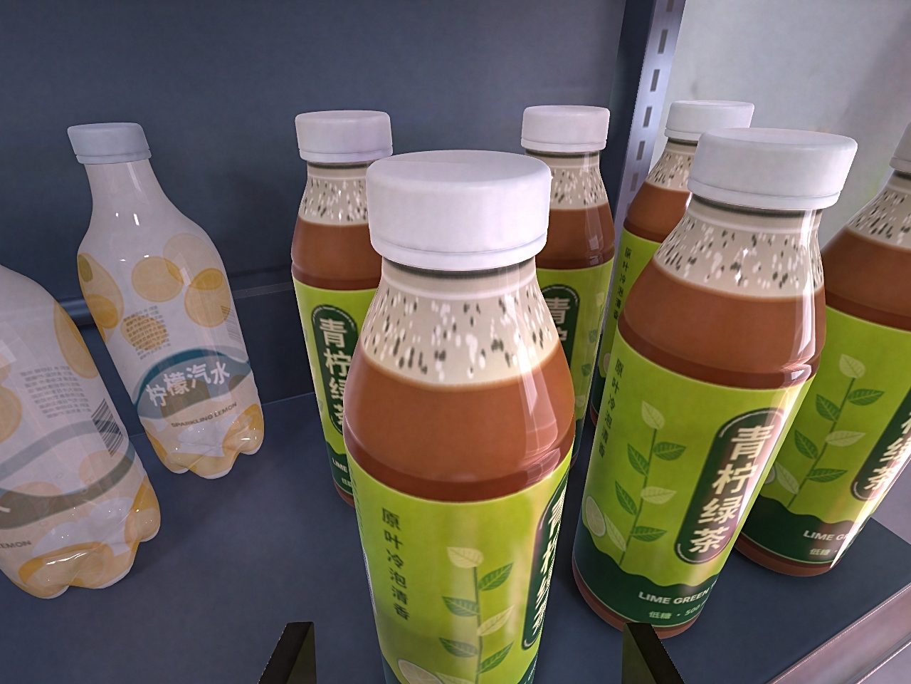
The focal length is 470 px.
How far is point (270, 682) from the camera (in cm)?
10.9
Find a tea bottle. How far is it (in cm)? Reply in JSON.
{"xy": [653, 473], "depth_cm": 16.6}
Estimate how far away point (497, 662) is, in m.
0.144
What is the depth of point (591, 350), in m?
0.251
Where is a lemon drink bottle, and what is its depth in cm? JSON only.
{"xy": [204, 365], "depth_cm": 25.8}
